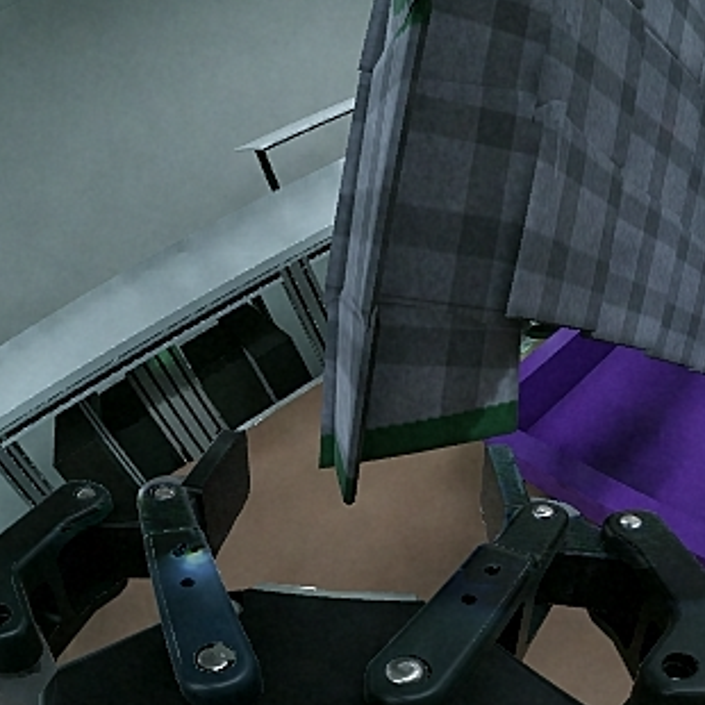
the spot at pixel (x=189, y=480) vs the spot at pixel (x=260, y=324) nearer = spot at pixel (x=189, y=480)
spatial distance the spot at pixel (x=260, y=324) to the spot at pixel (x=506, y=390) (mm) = 1388
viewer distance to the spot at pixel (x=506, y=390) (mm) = 202
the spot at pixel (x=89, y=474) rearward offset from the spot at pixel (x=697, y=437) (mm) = 962
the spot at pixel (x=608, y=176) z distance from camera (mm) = 207
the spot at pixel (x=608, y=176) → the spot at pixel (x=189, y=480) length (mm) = 202
